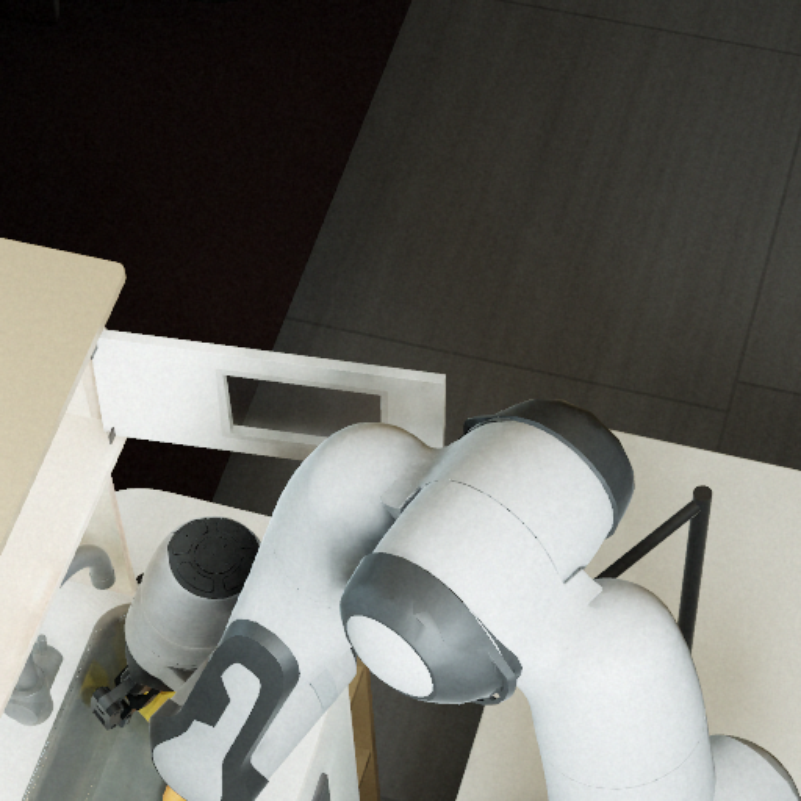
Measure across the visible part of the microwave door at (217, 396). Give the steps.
True size ~ 26.9 cm
Endpoints: (95, 380), (444, 426)
Size in pixels = sqrt((444 - 95)**2 + (426 - 380)**2) = 352 px
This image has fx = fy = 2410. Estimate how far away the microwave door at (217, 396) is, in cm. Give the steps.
Distance from the camera = focal length * true size / size in pixels = 2410 * 26.9 / 352 = 184.2 cm
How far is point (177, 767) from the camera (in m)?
1.787
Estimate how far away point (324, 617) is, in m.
1.622
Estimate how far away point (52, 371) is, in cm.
176.7
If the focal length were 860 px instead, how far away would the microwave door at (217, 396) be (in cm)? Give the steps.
Distance from the camera = focal length * true size / size in pixels = 860 * 26.9 / 352 = 65.7 cm
